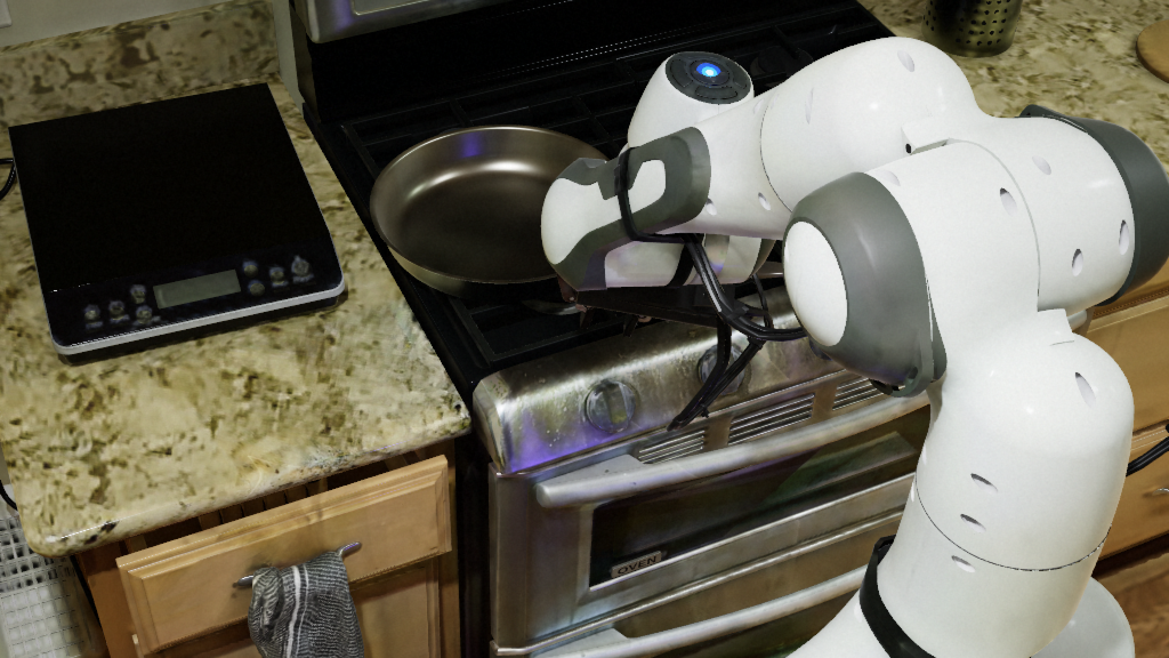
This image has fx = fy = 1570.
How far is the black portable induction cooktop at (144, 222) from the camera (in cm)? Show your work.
True size ~ 28.9 cm
Edges: (32, 247), (310, 186)
Size in the image = sqrt((310 - 32)**2 + (247 - 186)**2) = 285 px
Distance from the camera = focal length * true size / size in the image = 1570 * 28.9 / 285 = 159.2 cm
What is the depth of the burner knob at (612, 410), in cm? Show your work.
True size ~ 5.1 cm
Edges: (612, 381), (612, 432)
Size in the image = 432 - 381 = 51 px
Distance from the camera = focal length * true size / size in the image = 1570 * 5.1 / 51 = 157.0 cm
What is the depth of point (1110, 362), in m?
0.823
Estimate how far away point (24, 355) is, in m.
1.563
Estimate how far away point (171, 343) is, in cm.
158.3
